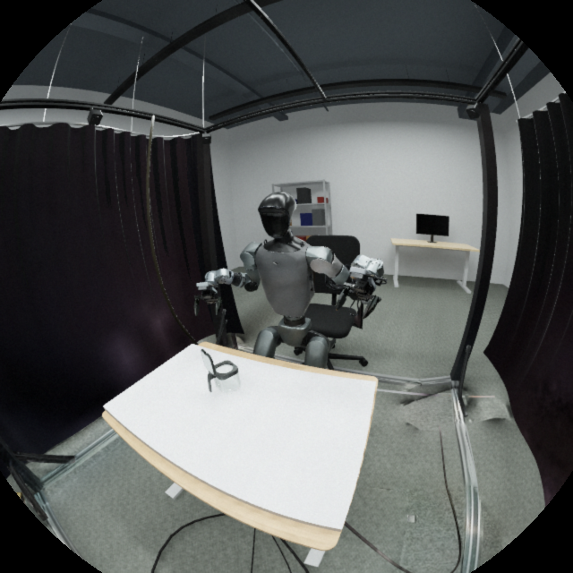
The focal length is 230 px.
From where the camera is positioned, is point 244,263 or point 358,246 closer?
point 244,263

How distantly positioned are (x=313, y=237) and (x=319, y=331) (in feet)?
2.515

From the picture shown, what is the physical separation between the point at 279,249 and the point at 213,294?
13.26 inches

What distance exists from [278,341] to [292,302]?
26.4 cm

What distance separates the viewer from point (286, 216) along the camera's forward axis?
72.6 cm

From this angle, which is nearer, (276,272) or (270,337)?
(276,272)

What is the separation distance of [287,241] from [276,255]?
6.5 cm

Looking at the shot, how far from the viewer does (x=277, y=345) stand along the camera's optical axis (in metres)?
1.051

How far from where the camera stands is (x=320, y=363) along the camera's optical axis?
926 millimetres

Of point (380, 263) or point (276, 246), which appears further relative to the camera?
point (276, 246)

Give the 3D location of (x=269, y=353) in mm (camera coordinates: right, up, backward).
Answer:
(-77, -294, -1004)

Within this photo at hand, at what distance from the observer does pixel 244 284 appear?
1043 millimetres

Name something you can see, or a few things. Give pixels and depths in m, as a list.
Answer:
- clear jar [220,374]: 0.669 m

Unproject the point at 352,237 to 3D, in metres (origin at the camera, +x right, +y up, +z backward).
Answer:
(0.499, 0.370, -1.707)

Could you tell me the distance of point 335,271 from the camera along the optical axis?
792 millimetres

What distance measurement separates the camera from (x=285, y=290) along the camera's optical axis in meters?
0.860

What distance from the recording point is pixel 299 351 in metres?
2.013

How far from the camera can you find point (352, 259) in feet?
5.697
